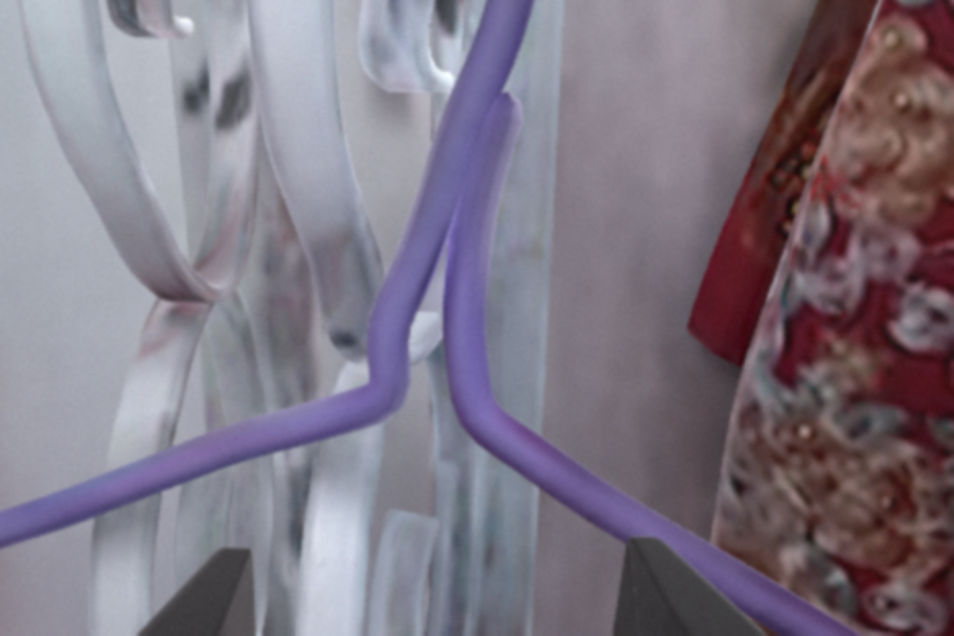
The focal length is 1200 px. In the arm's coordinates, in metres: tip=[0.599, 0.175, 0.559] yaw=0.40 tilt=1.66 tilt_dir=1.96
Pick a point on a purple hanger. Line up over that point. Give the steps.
Purple hanger: at (466, 171)
Where the gripper would land: below the picture
Offset right in the picture ~ 0.004 m
Offset up in the picture ~ 0.043 m
Picture right, in the arm's axes = (cos(yaw), sin(yaw)) = (cos(0.40), sin(0.40)) = (0.921, 0.389)
Picture up, in the arm's axes = (-sin(yaw), cos(yaw)) = (-0.389, 0.921)
Move = offset right * picture right + offset up * picture up = 0.004 * (0.921, 0.389) + 0.043 * (-0.389, 0.921) = (-0.013, 0.041) m
Goal = tip + move = (0.599, 0.175) + (-0.013, 0.041) = (0.586, 0.216) m
Length of the move = sqrt((-0.013)**2 + 0.041**2) = 0.043 m
Lined up before the move (within 0.02 m)? 0.043 >= 0.02, so no
